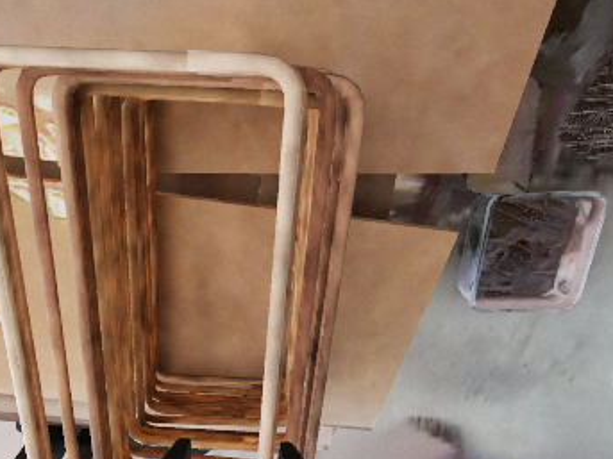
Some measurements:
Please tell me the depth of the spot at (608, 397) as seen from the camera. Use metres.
The depth is 1.602 m.
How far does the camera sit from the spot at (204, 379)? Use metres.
0.283 m or so.
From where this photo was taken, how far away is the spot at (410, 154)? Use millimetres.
About 275 mm.
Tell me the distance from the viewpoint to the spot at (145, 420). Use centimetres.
Its depth is about 23.5 cm.
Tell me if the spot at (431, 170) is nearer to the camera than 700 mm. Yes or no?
yes
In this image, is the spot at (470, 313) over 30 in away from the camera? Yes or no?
yes
